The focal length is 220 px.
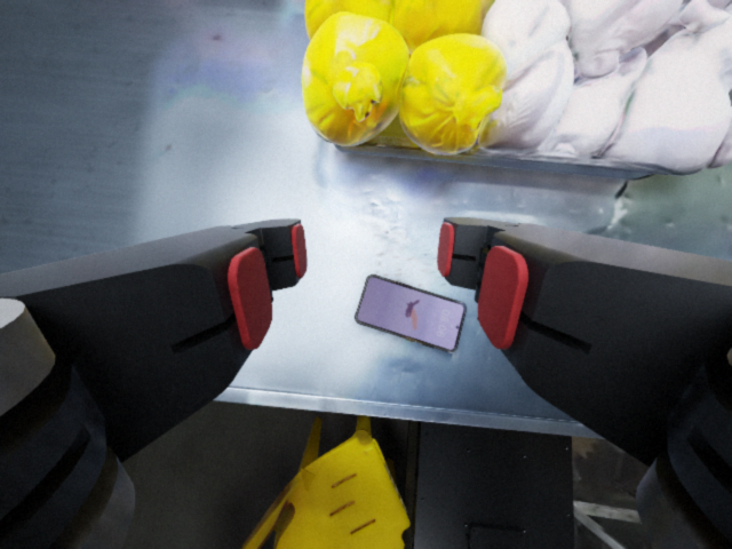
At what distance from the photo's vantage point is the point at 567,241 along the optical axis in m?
0.069

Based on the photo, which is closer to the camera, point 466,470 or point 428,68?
point 428,68

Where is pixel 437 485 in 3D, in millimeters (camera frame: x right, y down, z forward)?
(236, 696, 717)

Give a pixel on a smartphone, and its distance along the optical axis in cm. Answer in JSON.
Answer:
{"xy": [413, 312], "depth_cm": 34.1}

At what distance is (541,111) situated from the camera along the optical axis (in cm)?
26.8

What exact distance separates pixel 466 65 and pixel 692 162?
0.351 meters

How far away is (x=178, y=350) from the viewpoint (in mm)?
55

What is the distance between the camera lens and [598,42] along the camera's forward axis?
262 mm

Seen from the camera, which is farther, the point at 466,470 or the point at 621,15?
the point at 466,470

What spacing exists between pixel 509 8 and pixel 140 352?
43.2 cm

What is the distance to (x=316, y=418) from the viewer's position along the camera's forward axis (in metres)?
1.100

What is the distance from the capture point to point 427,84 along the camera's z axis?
215 mm

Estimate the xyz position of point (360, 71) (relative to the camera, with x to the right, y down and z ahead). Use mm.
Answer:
(-4, -163, 175)

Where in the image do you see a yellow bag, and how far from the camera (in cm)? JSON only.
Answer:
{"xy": [353, 54], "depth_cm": 19.4}

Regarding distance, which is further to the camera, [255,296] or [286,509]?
[286,509]

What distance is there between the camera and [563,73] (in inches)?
10.39

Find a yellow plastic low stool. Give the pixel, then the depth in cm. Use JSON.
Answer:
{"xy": [307, 498], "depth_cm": 75.3}

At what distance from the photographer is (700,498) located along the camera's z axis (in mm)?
31

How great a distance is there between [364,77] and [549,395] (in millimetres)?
230

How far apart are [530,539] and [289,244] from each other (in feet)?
3.888
